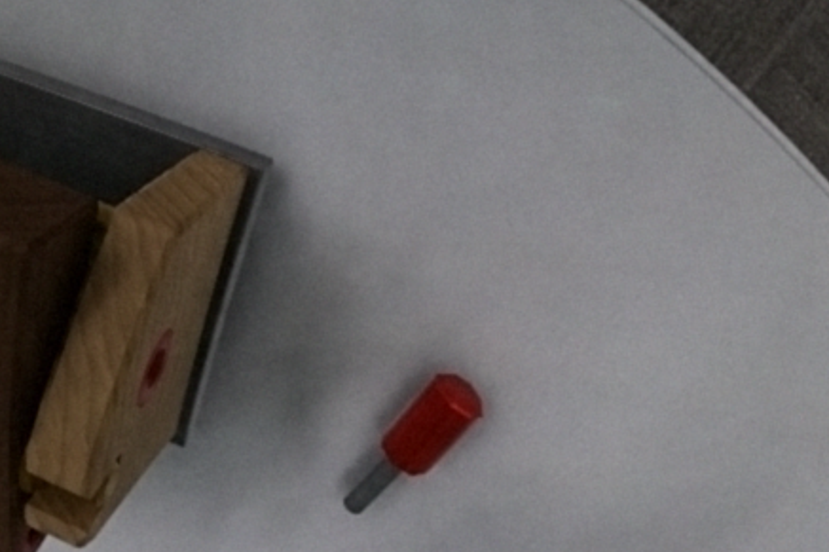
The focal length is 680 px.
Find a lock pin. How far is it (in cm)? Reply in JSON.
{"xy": [441, 427], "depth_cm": 17.3}
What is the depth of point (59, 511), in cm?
11.8
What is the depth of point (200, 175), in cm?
13.8
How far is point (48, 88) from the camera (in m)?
0.15
